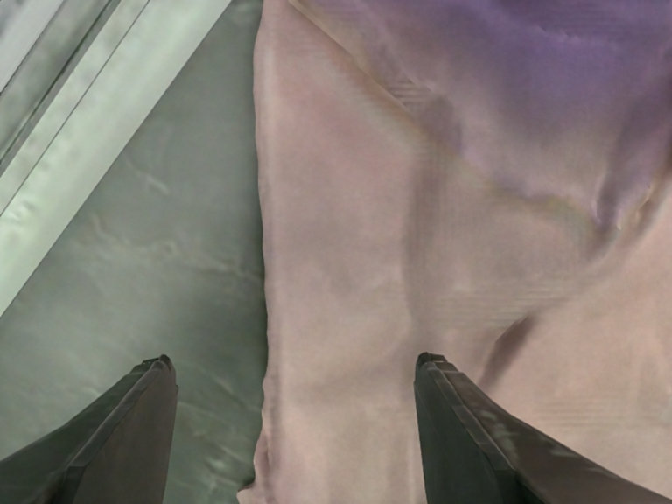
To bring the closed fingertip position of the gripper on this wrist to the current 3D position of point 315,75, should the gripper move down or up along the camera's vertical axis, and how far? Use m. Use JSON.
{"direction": "up", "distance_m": 0.068}

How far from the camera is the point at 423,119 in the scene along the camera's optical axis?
0.607 feet

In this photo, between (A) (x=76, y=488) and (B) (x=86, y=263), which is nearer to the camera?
(A) (x=76, y=488)

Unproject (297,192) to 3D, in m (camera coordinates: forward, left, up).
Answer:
(0.188, 0.011, 0.016)

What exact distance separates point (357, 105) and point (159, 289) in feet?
0.252

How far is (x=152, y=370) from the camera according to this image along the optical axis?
13.1 centimetres

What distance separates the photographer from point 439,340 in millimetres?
200

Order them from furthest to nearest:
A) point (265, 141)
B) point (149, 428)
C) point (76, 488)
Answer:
1. point (265, 141)
2. point (149, 428)
3. point (76, 488)

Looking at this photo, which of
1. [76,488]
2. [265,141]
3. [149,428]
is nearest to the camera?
[76,488]

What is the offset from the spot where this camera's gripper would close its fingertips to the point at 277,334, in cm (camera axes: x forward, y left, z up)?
(5.8, 0.8, -0.2)

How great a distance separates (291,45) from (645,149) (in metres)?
0.100

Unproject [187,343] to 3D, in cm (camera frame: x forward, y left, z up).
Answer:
(20.2, 4.4, -2.7)

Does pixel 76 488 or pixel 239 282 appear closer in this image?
pixel 76 488

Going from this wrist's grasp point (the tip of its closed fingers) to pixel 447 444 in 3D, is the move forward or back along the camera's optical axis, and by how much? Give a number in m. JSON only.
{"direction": "back", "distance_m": 0.023}

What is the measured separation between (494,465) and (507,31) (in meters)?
0.127

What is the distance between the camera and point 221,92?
0.607 ft

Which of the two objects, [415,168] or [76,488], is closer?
[76,488]

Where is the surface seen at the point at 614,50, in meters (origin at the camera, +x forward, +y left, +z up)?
(0.182, -0.074, 0.053)

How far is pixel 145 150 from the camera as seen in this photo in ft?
0.618

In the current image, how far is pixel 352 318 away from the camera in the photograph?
0.648 ft

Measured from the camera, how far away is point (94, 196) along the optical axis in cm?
19.1

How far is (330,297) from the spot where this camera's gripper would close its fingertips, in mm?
57

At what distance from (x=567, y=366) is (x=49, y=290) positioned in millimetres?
152

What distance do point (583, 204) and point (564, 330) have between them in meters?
0.037

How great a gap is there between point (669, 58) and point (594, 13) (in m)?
0.025

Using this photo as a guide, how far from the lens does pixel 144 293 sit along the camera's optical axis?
19.8 cm

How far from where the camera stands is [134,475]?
0.375 ft
